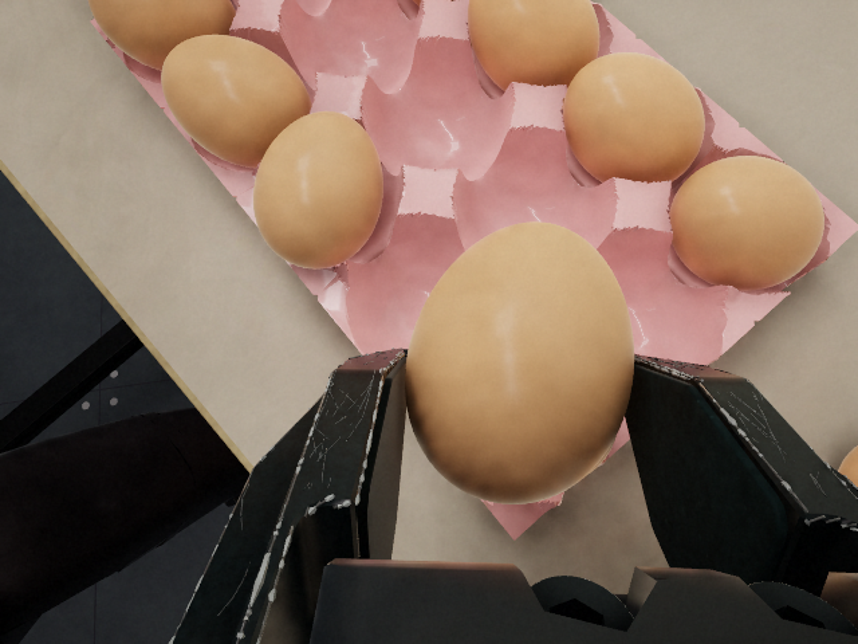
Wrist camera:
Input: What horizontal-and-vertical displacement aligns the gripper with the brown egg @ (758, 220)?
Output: 2.8 inches to the right, 0.5 inches up.
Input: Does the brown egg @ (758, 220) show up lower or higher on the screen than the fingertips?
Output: Higher.
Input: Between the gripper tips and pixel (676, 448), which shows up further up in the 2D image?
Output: The gripper tips.
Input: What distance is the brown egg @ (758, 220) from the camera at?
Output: 5.8 inches.
